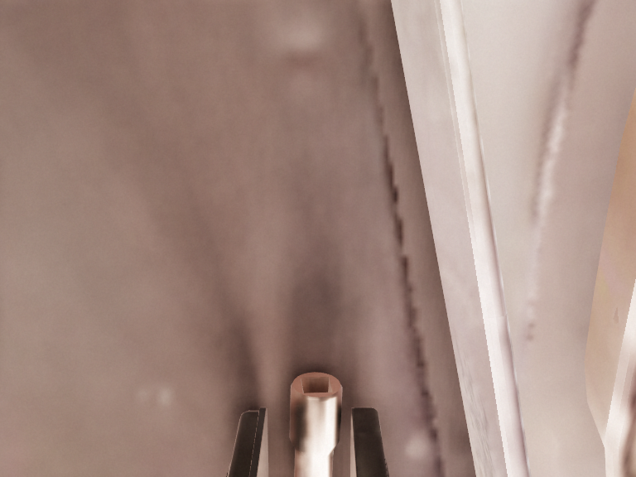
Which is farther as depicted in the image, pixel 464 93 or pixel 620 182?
pixel 620 182

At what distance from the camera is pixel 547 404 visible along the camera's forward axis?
0.605ft

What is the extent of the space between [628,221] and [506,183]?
0.029 meters

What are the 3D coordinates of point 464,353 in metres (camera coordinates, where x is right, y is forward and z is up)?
(0.032, 0.161, -0.025)

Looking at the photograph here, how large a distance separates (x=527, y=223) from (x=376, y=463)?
0.216 feet

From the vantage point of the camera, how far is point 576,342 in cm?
18.1

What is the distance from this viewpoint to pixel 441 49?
11.5cm

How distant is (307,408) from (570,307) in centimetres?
6.8

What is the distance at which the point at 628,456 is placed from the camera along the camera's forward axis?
14.4 centimetres

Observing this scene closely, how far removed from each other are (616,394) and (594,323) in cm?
2.9

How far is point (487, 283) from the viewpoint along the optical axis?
0.399 ft

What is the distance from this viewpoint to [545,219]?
173 millimetres

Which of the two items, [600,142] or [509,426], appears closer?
[509,426]

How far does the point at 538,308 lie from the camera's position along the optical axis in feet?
0.584

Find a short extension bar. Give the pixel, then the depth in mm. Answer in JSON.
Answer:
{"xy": [319, 436], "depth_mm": 168}

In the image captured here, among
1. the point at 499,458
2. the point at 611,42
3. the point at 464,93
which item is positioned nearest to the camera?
the point at 464,93

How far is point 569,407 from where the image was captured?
185mm

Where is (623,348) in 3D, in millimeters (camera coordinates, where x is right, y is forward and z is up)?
(58, 141, -21)
